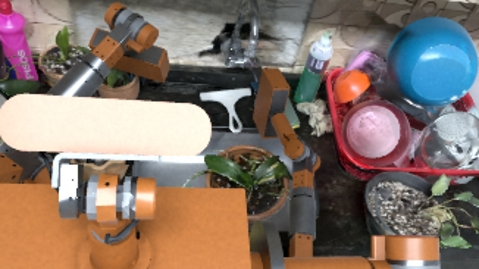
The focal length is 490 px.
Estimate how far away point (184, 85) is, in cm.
141.3
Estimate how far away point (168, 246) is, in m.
0.50
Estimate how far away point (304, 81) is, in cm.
139.0
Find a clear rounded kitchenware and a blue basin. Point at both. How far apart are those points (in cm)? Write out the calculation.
Clear rounded kitchenware: pixel (462, 137), depth ≈ 128.3 cm
Blue basin: pixel (416, 58), depth ≈ 117.8 cm
Gap in the image plane ≈ 24.1 cm
Depth gap = 128.3 − 117.8 = 10.5 cm
Total distance = √(gap in the image plane² + depth gap²) = √(24.1² + 10.5²) = 26.3 cm
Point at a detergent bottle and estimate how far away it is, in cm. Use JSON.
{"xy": [309, 87], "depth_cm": 139.6}
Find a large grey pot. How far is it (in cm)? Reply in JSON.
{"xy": [387, 200], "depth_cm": 121.9}
